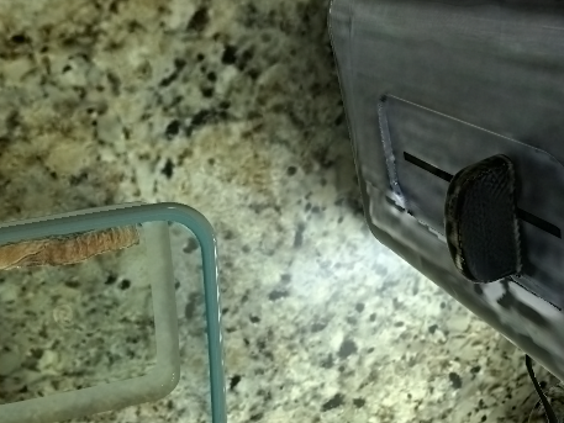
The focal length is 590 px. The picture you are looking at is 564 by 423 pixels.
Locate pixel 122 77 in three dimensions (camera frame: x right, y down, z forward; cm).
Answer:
(-8.6, -7.3, 30.3)

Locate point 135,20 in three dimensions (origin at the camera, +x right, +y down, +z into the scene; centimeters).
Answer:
(-7.7, -10.1, 29.4)

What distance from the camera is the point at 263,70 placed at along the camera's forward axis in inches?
13.13

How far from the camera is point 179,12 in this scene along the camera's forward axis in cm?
30.2

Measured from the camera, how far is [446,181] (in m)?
0.286

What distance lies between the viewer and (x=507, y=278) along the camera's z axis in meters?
0.269

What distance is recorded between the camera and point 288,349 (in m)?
0.416

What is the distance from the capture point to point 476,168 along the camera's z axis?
232mm

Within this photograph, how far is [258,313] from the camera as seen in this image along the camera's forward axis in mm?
396

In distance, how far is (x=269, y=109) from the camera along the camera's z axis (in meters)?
0.344

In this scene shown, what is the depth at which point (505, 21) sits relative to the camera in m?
0.212
